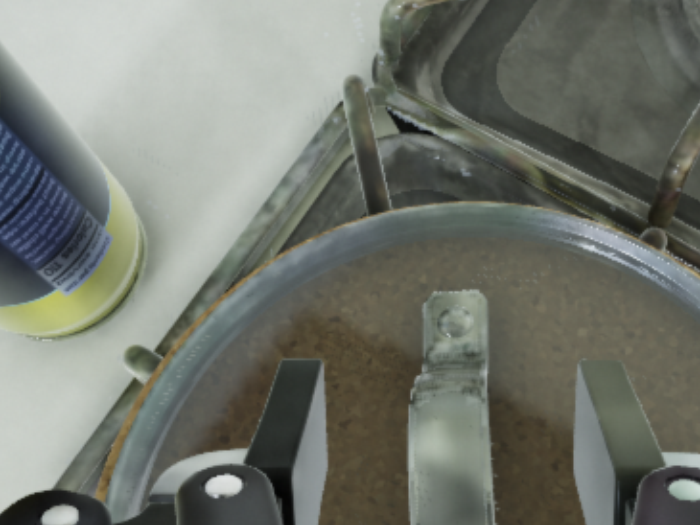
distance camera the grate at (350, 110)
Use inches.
11.9 inches
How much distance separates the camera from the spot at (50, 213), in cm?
27.6 centimetres
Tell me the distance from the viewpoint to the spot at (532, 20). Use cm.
36.8 centimetres
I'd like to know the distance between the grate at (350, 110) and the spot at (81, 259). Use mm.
84 millimetres
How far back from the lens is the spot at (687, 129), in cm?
28.6 centimetres
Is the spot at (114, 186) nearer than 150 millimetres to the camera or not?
no
